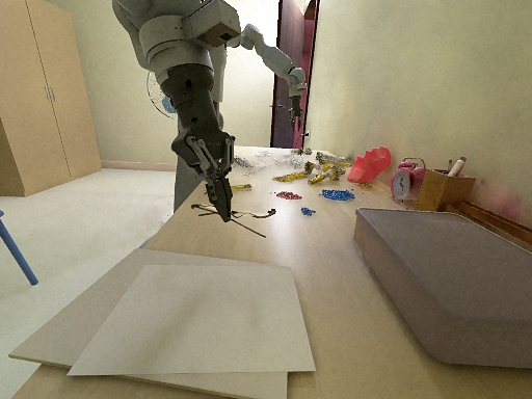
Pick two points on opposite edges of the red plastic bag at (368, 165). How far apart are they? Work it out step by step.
Real size: about 9.3 cm
Edge pixels: (365, 153), (372, 179)
Apparent size = sqrt((372 - 365)^2 + (179 - 153)^2) = 27 px
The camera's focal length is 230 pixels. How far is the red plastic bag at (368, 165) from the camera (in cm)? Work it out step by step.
Depth = focal length * real size / apparent size = 230 * 9.3 / 27 = 79.2 cm
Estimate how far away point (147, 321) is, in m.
0.221
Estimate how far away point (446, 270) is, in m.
0.240
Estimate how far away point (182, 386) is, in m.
0.172
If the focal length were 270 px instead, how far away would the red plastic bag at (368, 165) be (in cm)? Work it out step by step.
Depth = focal length * real size / apparent size = 270 * 9.3 / 27 = 93.0 cm
